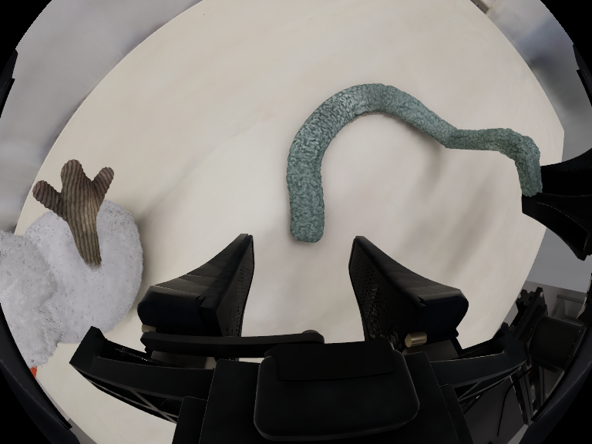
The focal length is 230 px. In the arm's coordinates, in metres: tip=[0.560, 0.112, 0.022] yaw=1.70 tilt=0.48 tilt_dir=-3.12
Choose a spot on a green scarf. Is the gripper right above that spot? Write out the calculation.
Green scarf: pixel (307, 183)
Spot straight below the gripper: (292, 239)
Gap right in the picture ≈ 0.011 m
Gap up in the picture ≈ 0.051 m
Picture right, in the arm's axes = (cos(yaw), sin(yaw)) = (cos(1.70), sin(1.70)) = (-0.129, 0.992)
Picture up, in the arm's axes = (-sin(yaw), cos(yaw)) = (-0.992, -0.129)
Move = gap right · picture right + gap up · picture up = 0.011 · (-0.129, 0.992) + 0.051 · (-0.992, -0.129) = (-0.052, 0.004) m
New position = tip + move = (0.560, 0.112) + (-0.052, 0.004) = (0.508, 0.116) m
Distance to move = √((-0.052)² + 0.004²) = 0.052 m
Lined up (within 0.02 m)? 0.052 ≥ 0.02, so no
